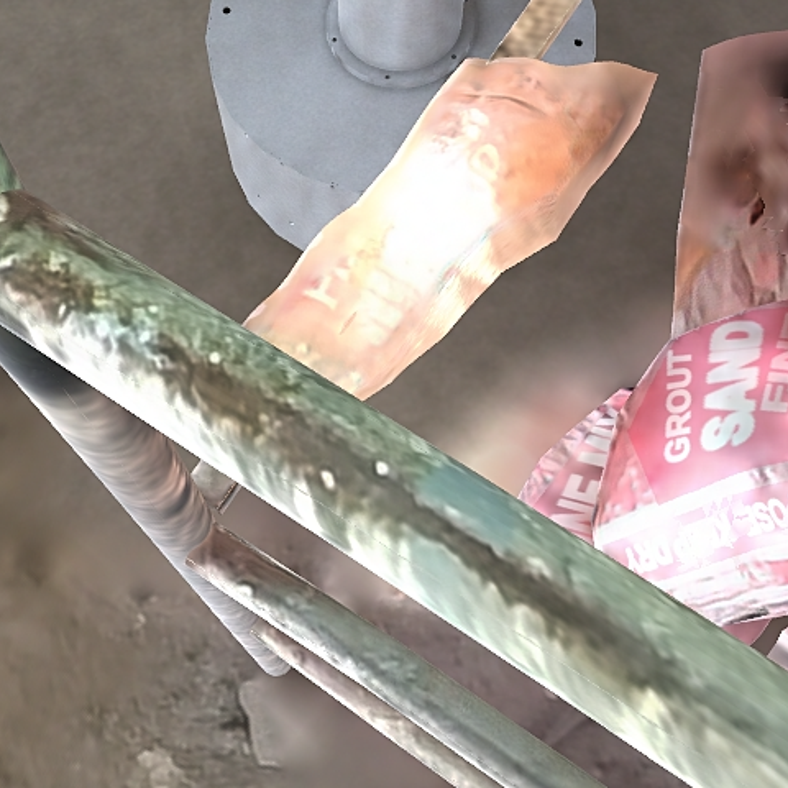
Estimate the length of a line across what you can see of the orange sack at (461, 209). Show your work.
True span ≈ 12.6 cm
Endpoints: (395, 154), (521, 260)
Apparent span = √((521 - 395)² + (260 - 154)²) = 165 px
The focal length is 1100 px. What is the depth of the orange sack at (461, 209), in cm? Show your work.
Distance = focal length × true span / apparent span = 1100 × 12.6 / 165 = 84.0 cm
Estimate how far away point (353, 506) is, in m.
0.29
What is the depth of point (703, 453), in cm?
107.4
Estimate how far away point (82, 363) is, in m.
0.31
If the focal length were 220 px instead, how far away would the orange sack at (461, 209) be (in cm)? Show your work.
Distance = focal length × true span / apparent span = 220 × 12.6 / 165 = 16.8 cm
